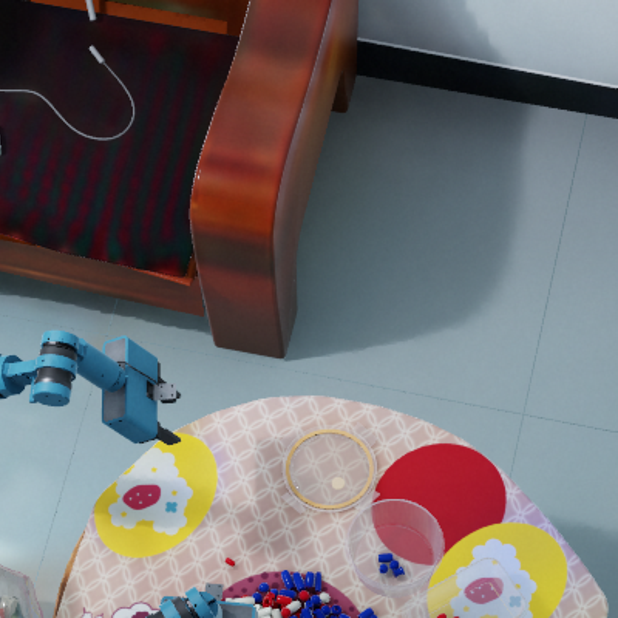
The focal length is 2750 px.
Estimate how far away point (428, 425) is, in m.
4.51
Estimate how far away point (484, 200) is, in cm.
531.4
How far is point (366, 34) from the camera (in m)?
5.37
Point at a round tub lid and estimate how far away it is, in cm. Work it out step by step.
Pixel: (339, 481)
Edge pixels: (283, 469), (376, 466)
Apparent size = √((376 − 283)² + (469 − 466)²) = 93 px
Physical size ≈ 15.2 cm
Distance from the camera = focal length × physical size ÷ apparent size = 2750 × 15.2 ÷ 93 = 449.5 cm
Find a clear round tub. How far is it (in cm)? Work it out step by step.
Pixel: (424, 550)
Edge pixels: (359, 580), (429, 511)
Apparent size = √((429 − 359)² + (580 − 511)²) = 98 px
Physical size ≈ 16.0 cm
Distance from the camera = focal length × physical size ÷ apparent size = 2750 × 16.0 ÷ 98 = 449.0 cm
